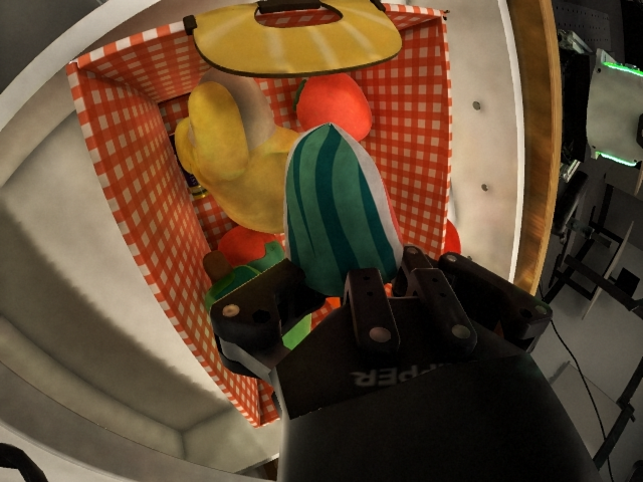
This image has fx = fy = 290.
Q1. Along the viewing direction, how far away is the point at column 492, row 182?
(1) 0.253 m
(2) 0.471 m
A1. 1

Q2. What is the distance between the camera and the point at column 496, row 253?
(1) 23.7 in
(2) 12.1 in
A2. 2

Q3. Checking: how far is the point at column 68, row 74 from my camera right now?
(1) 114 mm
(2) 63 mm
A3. 2

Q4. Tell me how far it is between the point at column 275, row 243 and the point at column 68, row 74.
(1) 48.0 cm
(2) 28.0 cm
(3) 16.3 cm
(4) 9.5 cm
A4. 3

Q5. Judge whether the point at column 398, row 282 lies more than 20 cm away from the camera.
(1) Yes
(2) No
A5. 2

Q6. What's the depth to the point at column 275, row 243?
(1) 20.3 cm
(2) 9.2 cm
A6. 1

